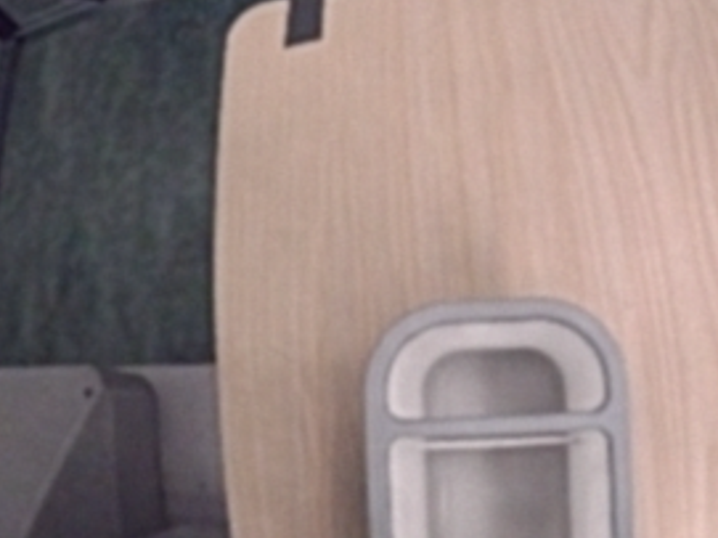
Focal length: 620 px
1. Judging by depth only, is the spot at pixel (552,64) nearer to the viewer than the spot at pixel (716,361)? Yes or no?
No
2. i need the depth for the spot at pixel (351,401)
294 millimeters
3. How far do you reckon the spot at pixel (552,64) is from the spot at pixel (716,361)?
181 millimeters
4. What's the depth to the spot at pixel (385,343)?
183 millimeters
5. How much distance lies between the spot at pixel (351,401) and the spot at pixel (398,215), point to point?
95 millimeters
6. please estimate depth for the spot at pixel (398,215)
311 millimeters
